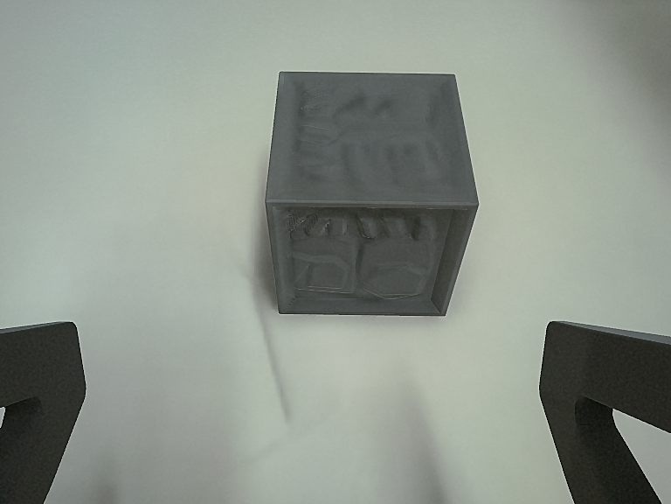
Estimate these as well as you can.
| depth order the dark grey block at column 404, row 179 vs pixel column 661, row 392 - farther | dark grey block at column 404, row 179 |
| depth order pixel column 313, row 355 vs pixel column 536, row 72 - farther | pixel column 536, row 72 |
| depth order pixel column 93, row 479 vs pixel column 393, row 45 - farther | pixel column 393, row 45 |
| depth order pixel column 484, row 153 vs pixel column 175, row 7 - farther | pixel column 175, row 7 |
